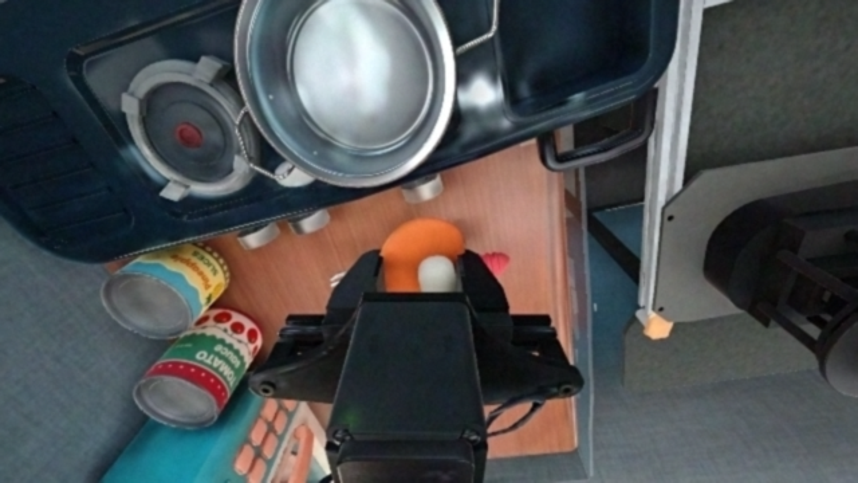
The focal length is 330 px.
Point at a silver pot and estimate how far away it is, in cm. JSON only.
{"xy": [390, 74], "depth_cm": 17.7}
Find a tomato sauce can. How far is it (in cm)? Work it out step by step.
Position in the image: (227, 333)
Endpoints: (174, 342), (230, 394)
Span in pixels = √((230 − 174)² + (394 − 342)²) = 76 px
Actual span ≈ 6.5 cm
Depth = focal length × actual span / span in pixels = 330 × 6.5 / 76 = 28.2 cm
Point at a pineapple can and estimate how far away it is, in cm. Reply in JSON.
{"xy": [162, 294], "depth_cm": 25.0}
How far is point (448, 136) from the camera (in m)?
0.20
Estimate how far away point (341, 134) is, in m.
0.19
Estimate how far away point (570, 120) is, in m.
0.20
